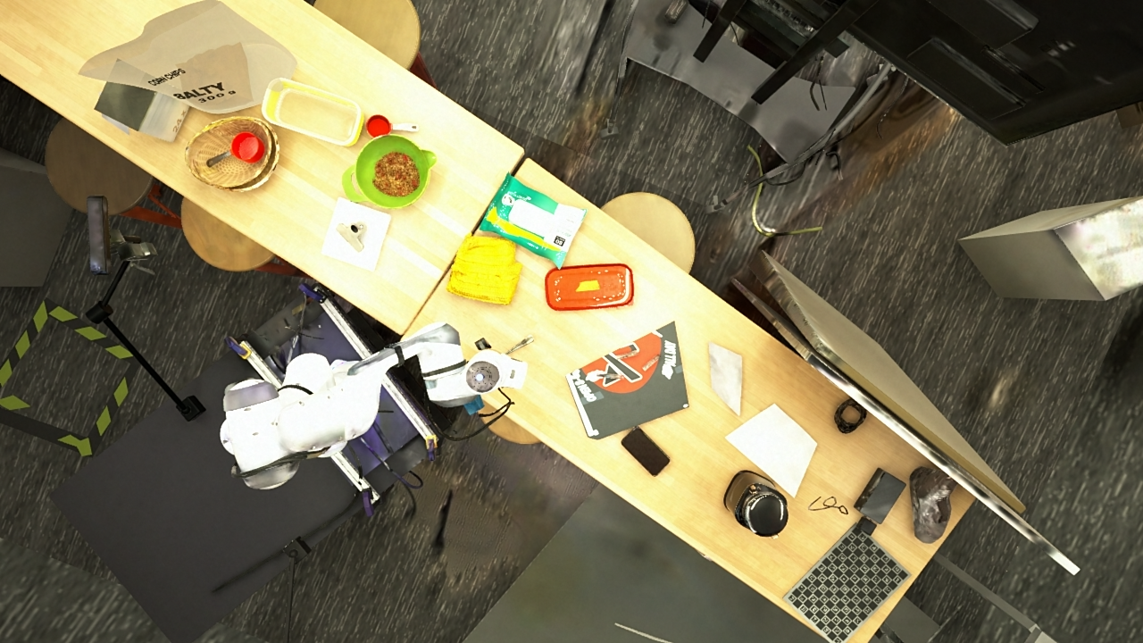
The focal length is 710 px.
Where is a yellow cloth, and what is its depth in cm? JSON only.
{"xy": [490, 261], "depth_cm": 187.6}
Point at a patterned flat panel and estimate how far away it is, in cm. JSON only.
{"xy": [845, 594], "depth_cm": 195.9}
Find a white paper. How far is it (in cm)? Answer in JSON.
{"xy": [774, 450], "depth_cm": 193.8}
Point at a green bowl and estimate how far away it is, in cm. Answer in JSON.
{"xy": [370, 193], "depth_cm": 185.3}
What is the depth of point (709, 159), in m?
2.862
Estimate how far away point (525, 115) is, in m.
2.843
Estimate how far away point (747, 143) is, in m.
2.860
